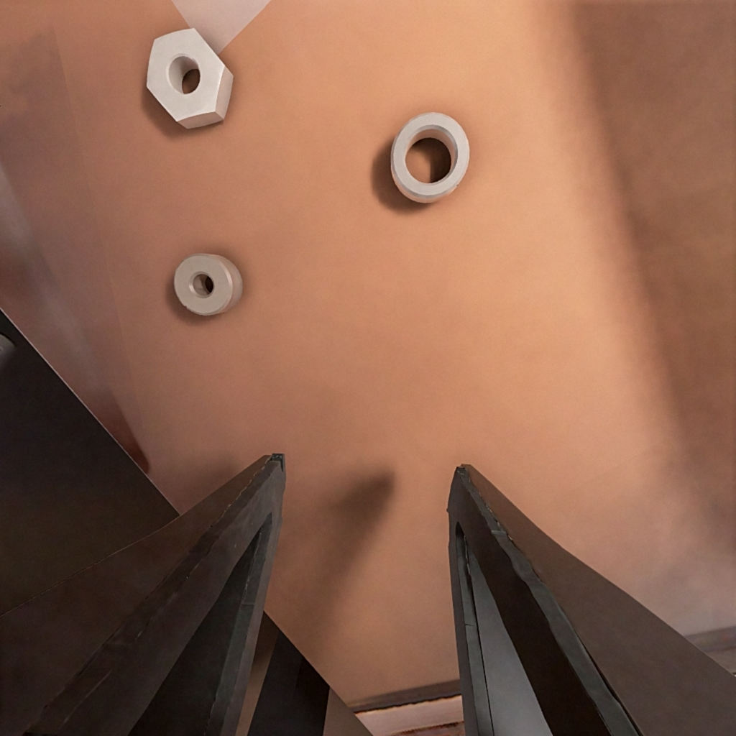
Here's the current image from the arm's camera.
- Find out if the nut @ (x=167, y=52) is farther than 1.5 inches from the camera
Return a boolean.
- true
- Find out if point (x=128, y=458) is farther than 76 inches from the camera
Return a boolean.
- false
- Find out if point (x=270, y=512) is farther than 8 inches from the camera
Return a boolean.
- false
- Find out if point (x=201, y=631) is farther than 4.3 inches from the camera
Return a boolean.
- false
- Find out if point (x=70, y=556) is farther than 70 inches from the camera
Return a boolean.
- false
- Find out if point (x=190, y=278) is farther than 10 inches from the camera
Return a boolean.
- false
